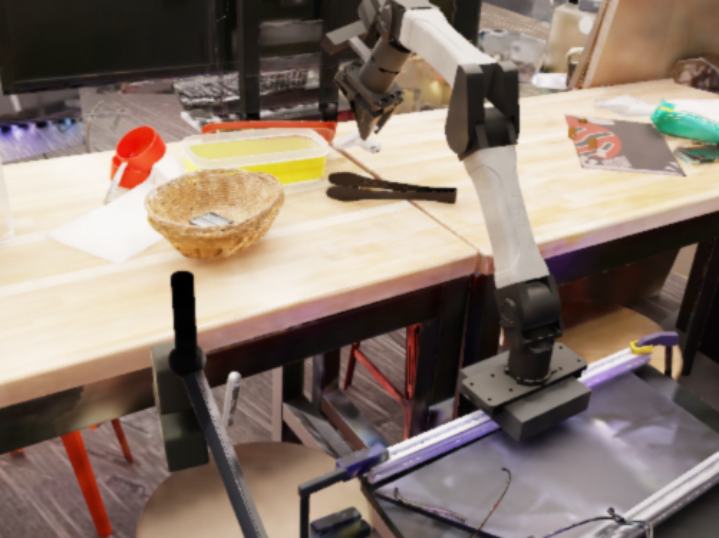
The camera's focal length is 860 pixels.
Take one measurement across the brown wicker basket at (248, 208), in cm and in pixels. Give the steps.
Real size ~ 18.2 cm
Edges: (145, 200), (278, 200)
Apparent size = 278 - 145 = 133 px
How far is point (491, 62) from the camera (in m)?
1.217
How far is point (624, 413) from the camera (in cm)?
132.9
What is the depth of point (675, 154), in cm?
185.8
